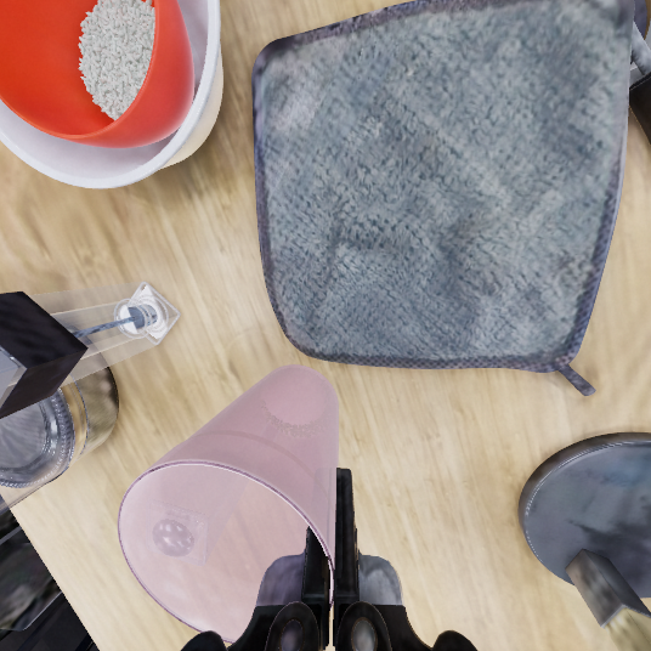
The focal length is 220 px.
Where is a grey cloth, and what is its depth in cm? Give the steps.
Pixel: (507, 187)
Endpoints: (253, 160), (622, 181)
Span in the image = √((622 - 253)² + (181 - 160)²) = 370 px
Physical span ≈ 21.9 cm
Depth = focal length × physical span / span in the image = 220 × 21.9 / 370 = 13.0 cm
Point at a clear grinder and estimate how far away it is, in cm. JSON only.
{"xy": [66, 337], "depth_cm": 12.0}
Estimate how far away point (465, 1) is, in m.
0.121
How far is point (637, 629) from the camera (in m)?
0.141
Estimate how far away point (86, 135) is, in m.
0.114
